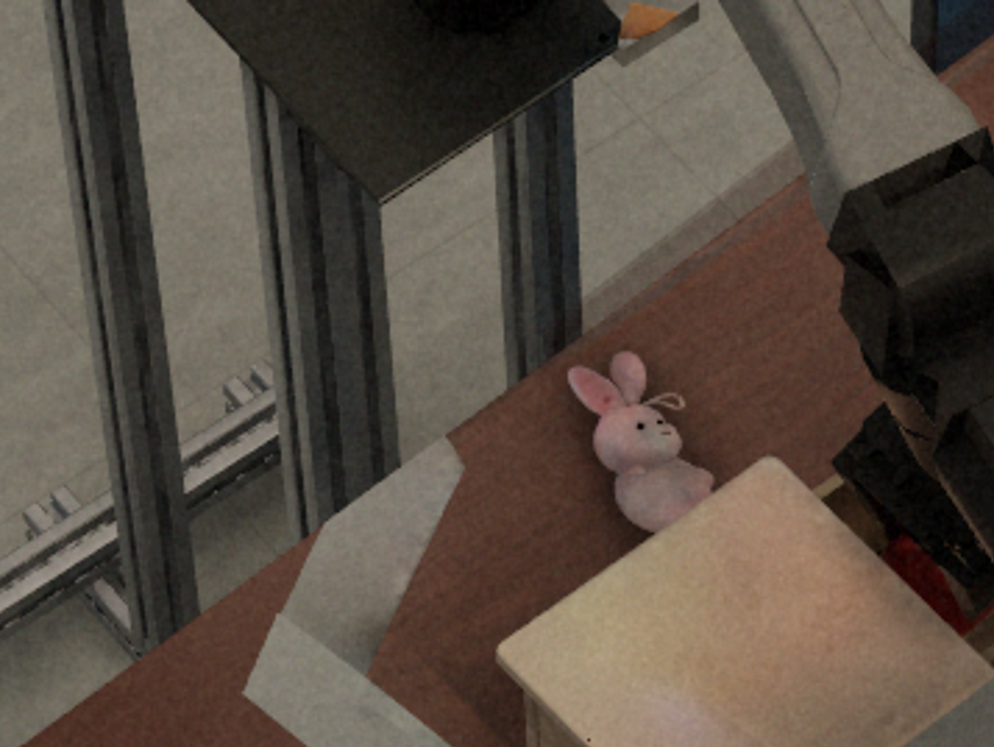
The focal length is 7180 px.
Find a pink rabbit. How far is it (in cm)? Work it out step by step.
Position in the image: (680, 483)
Edges: (598, 456), (673, 427)
Apparent size = sqrt((673 - 598)**2 + (456 - 427)**2) = 80 px
Actual size ~ 3.6 cm
Depth = focal length * actual size / apparent size = 7180 * 3.6 / 80 = 323.1 cm
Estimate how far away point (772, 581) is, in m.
3.05
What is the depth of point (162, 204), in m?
4.22
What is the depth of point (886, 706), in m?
3.02
